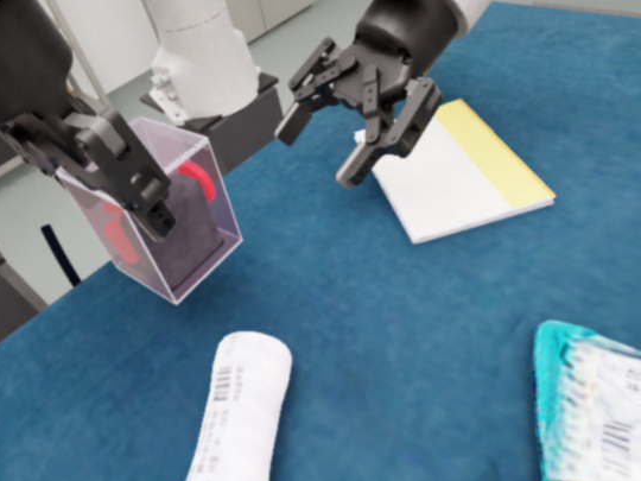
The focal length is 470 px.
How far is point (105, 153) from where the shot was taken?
0.761 ft

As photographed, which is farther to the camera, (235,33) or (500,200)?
(235,33)

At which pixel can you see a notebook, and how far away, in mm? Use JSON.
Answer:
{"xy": [449, 170], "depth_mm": 549}

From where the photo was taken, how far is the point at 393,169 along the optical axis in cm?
56.8

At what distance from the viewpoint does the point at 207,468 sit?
30.9 centimetres

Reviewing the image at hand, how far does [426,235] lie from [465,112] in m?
0.220

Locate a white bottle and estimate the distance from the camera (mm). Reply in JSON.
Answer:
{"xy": [220, 457], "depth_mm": 313}

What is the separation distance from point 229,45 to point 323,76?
344 millimetres

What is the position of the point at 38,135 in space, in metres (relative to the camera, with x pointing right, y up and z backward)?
(-0.160, 0.059, -0.251)

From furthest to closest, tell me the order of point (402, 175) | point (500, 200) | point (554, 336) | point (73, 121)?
point (402, 175) → point (500, 200) → point (554, 336) → point (73, 121)

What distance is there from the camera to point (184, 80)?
0.699 metres

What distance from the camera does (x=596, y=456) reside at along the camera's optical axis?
30.3 cm

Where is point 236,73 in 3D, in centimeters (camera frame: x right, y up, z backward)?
(-13.2, 26.4, -72.2)

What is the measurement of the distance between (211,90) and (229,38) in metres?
0.081

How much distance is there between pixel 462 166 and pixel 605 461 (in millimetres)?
330

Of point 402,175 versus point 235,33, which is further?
point 235,33

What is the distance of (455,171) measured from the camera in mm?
546

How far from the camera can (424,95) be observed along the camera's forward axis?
363mm

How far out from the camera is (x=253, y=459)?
32.0 centimetres
